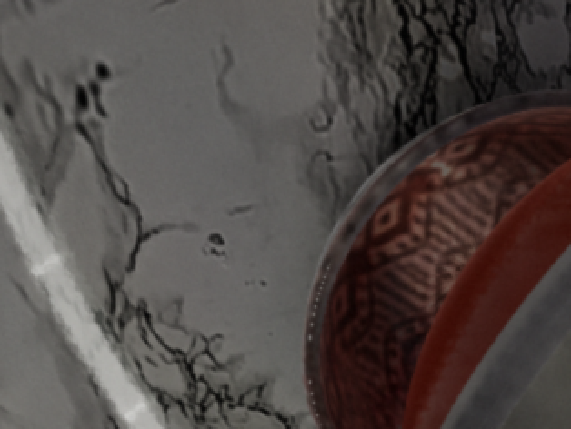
What's nearer the camera in this picture, pixel <510, 249> or pixel <342, 337>?
Pixel <510, 249>.
i need the depth for pixel <211, 242>
17.1 cm.
How much distance separates the camera from pixel <557, 202>?
6.1 cm.
Need depth of pixel <95, 360> from the camera.
17.8 cm.
Straight-line distance, pixel <510, 249> to pixel <355, 308>?
9.9 cm.
Need depth of pixel <99, 340> from the camera.
17.7 cm.
Please tell me the depth of pixel <355, 308> as seen from the camera.
15.9 cm.
Pixel <99, 340> to pixel <95, 360>, how far?
0.8 cm.
